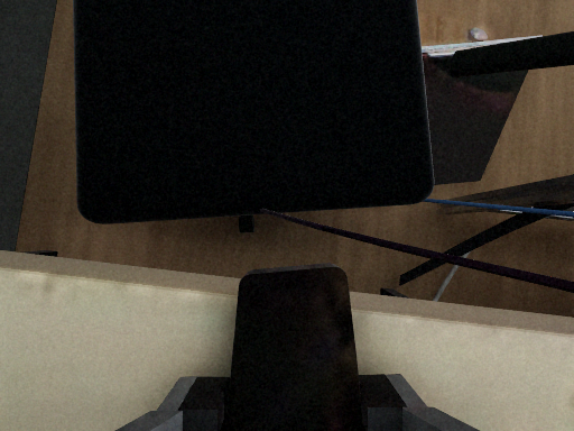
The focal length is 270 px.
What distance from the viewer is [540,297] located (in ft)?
2.630

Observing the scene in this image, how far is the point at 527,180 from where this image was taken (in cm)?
82.2

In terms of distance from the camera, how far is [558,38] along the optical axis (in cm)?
29.0

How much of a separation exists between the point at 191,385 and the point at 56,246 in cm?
99.9

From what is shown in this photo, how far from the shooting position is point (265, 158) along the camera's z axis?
368mm

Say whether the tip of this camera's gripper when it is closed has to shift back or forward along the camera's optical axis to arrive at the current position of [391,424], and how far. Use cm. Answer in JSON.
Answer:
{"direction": "back", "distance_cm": 1.8}

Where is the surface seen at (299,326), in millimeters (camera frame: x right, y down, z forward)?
(3, 28, 69)

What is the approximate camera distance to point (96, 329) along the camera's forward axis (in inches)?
3.59

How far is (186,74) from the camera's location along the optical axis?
0.375 m

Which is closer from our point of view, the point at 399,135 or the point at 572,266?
the point at 399,135

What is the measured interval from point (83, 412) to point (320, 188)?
1.040ft

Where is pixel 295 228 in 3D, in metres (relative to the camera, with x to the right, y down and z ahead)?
(0.026, 0.039, 0.813)

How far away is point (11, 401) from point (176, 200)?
0.294 m

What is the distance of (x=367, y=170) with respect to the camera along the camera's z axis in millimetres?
368

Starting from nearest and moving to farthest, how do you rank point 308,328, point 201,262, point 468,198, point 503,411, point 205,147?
point 308,328 → point 503,411 → point 205,147 → point 468,198 → point 201,262

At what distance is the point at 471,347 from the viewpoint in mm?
91

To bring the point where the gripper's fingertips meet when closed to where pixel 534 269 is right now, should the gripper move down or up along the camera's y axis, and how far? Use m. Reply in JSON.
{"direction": "down", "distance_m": 0.109}

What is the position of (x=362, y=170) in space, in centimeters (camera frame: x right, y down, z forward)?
(10.4, -6.3, 36.8)

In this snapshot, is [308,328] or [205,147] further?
[205,147]

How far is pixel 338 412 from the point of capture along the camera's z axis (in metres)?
0.068

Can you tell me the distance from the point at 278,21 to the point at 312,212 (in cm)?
51.9

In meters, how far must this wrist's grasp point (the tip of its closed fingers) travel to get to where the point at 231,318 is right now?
0.030

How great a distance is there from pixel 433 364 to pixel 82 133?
1.531 ft

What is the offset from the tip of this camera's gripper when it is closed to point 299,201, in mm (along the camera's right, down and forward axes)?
(17, -75, 290)

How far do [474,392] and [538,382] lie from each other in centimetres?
2.2

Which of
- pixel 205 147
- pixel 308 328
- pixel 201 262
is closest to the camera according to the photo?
pixel 308 328

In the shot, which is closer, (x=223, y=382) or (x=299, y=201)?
(x=223, y=382)
